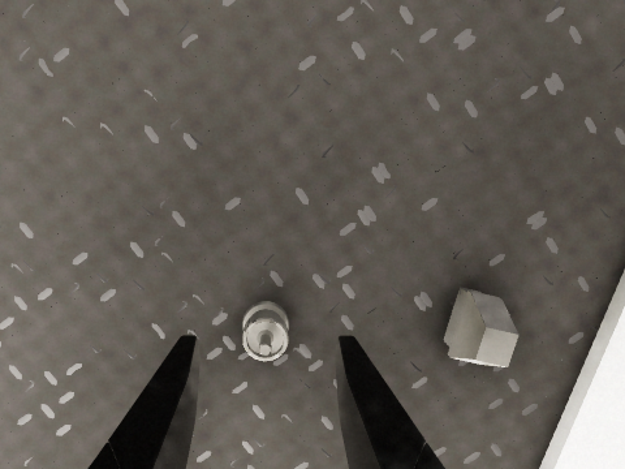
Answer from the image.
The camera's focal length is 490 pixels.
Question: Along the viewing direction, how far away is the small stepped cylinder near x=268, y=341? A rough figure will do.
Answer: 14 cm

